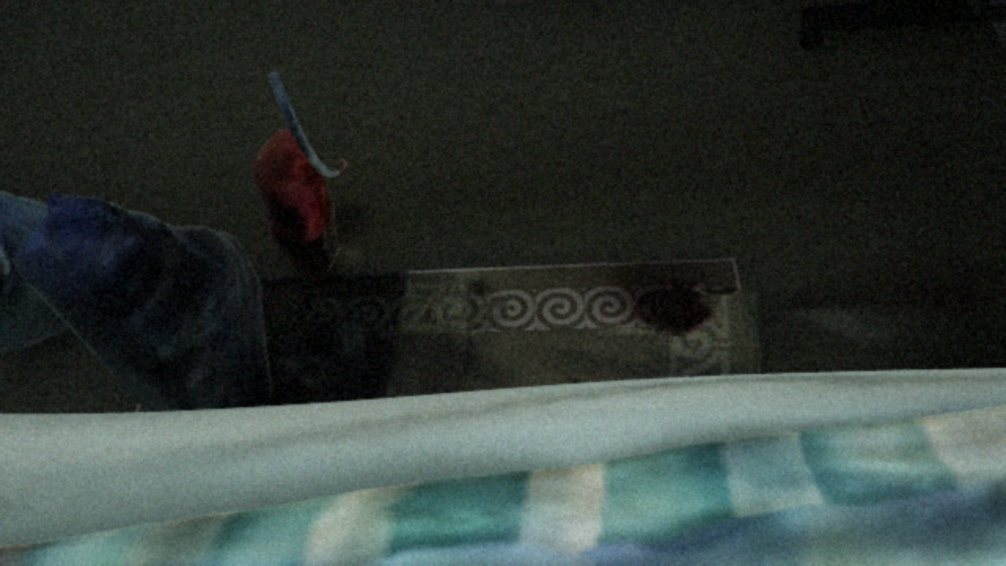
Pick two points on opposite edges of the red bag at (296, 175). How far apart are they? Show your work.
Real span ≈ 13.9 cm
Edges: (251, 171), (326, 178)
Apparent span = √((326 - 251)² + (178 - 171)²) = 75 px
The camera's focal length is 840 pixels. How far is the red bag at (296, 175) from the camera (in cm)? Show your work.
Depth = focal length × real span / apparent span = 840 × 13.9 / 75 = 155.7 cm
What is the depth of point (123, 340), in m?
1.296
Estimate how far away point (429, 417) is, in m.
0.315
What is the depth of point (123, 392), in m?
1.676
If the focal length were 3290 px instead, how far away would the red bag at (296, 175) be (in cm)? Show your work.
Depth = focal length × real span / apparent span = 3290 × 13.9 / 75 = 609.7 cm
